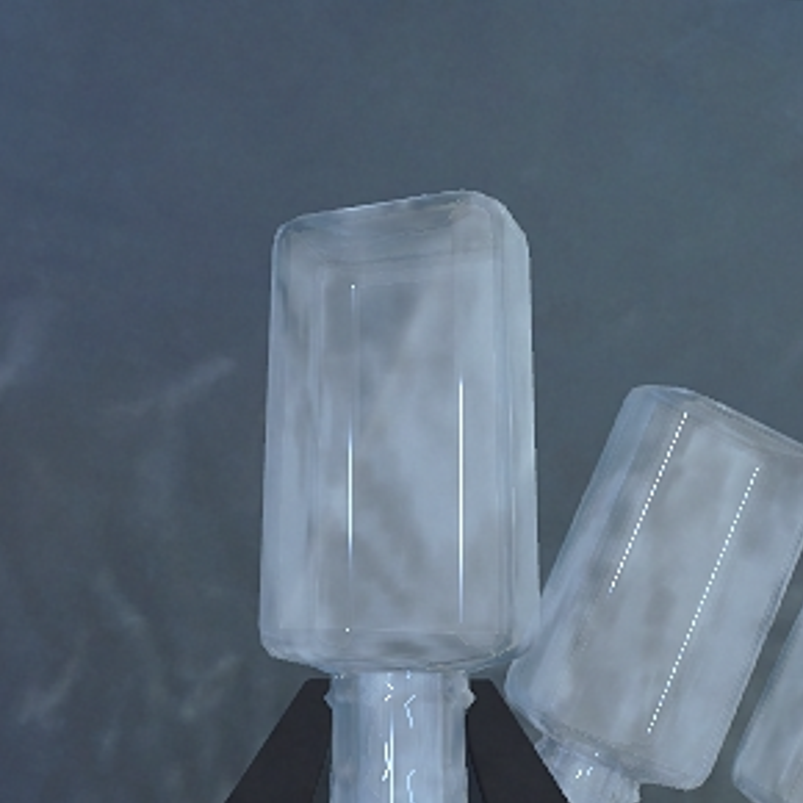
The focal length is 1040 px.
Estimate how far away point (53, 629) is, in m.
0.168
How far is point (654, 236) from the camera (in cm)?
19.0
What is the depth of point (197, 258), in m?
0.172
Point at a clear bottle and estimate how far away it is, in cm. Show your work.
Location: (372, 430)
Opposite edges: (263, 515), (537, 515)
Size in the image = 537 - 263 = 274 px
Actual size ≈ 3.6 cm
Distance = focal length × actual size / size in the image = 1040 × 3.6 / 274 = 13.7 cm
